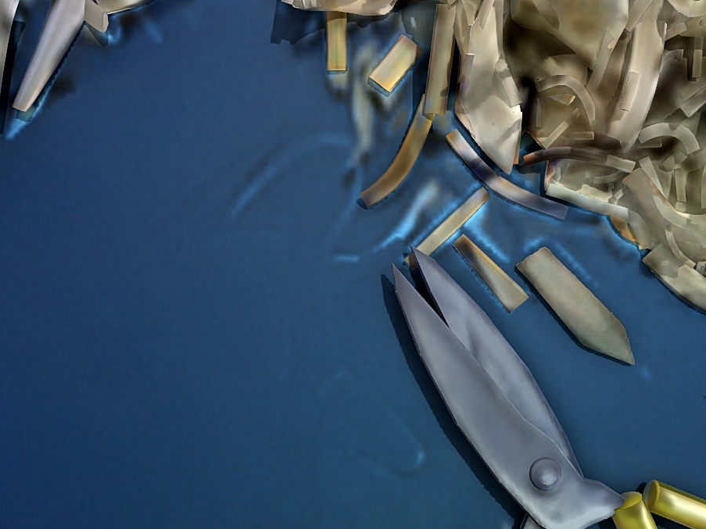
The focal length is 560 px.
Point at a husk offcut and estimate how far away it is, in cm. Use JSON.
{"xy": [569, 305], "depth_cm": 19.6}
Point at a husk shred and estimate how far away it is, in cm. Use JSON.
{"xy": [540, 207], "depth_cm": 19.9}
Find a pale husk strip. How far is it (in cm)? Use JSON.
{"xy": [42, 67], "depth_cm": 20.0}
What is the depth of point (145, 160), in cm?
20.2
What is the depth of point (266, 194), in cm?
20.1
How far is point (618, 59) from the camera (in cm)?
17.5
